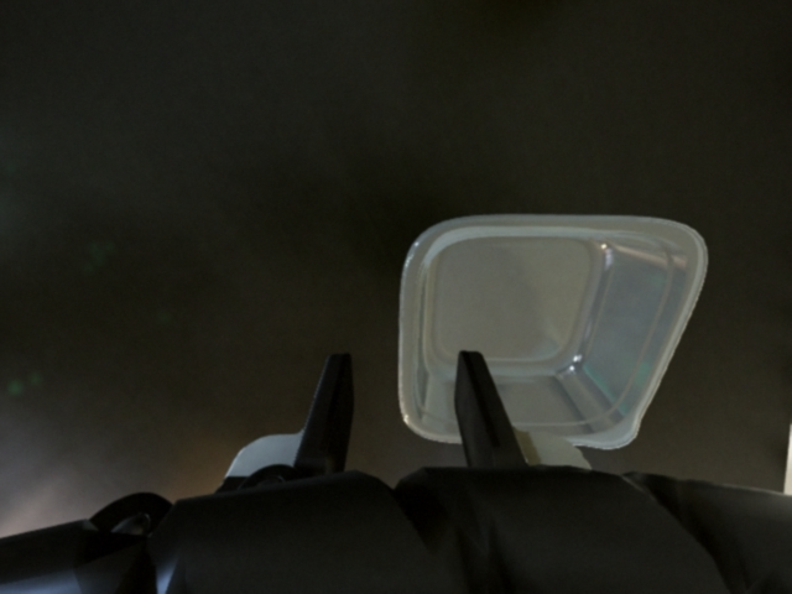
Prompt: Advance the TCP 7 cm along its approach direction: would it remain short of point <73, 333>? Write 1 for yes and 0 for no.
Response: 0

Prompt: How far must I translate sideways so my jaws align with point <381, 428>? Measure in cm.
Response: 1.0 cm left.

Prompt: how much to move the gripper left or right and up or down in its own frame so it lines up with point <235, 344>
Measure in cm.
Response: 7.7 cm left, 1.9 cm down.

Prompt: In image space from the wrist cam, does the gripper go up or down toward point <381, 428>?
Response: Down.

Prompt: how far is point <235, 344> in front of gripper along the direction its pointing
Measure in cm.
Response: Roughly 4.7 cm.

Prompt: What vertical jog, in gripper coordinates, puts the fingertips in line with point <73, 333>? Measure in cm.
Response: 1.4 cm down.

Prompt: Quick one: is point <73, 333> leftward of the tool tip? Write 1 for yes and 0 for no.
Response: 1

